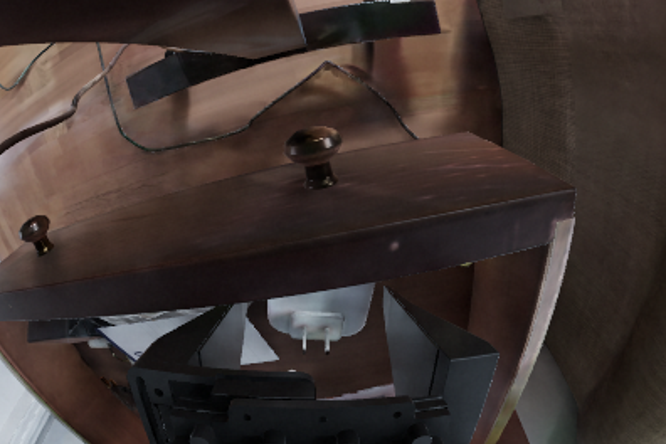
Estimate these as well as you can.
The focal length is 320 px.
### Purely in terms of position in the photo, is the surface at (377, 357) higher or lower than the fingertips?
Lower

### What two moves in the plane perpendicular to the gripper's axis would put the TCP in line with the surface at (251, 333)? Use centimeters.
4.0 centimeters left, 3.5 centimeters down

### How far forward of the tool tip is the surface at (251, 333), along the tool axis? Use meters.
0.022 meters

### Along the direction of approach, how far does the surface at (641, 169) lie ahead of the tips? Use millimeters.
91 millimeters

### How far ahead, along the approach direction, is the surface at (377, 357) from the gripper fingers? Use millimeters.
42 millimeters

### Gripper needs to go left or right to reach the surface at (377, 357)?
Right

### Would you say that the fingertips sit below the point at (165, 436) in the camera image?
No

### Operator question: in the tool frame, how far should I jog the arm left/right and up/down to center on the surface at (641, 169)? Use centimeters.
42.6 centimeters right, 10.2 centimeters up

